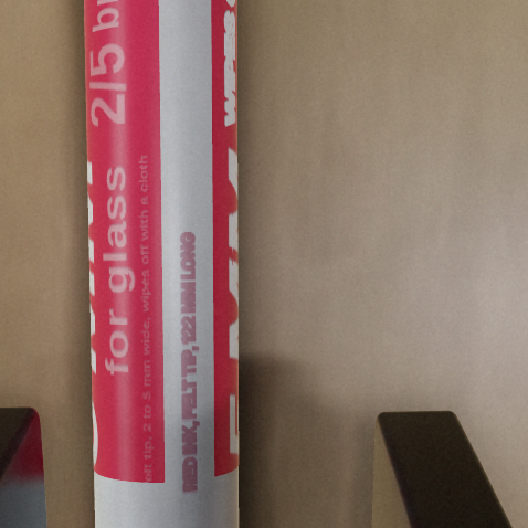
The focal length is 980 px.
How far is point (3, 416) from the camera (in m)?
0.087
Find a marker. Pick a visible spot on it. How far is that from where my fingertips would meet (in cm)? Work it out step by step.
Where the fingertips would meet: pixel (210, 512), depth ≈ 9.5 cm
Marker: pixel (161, 472), depth ≈ 10.6 cm
Ahead = object depth − fingertip depth = 10.6 − 9.5 = 1.1 cm
Right of the fingertips ≈ -0.6 cm
Down from the fingertips ≈ -0.1 cm
Distance = √(ahead² + right² + down²) = √(1.1² + (-0.6)² + (-0.1)²) = 1.3 cm
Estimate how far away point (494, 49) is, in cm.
12.4
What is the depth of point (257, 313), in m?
0.124
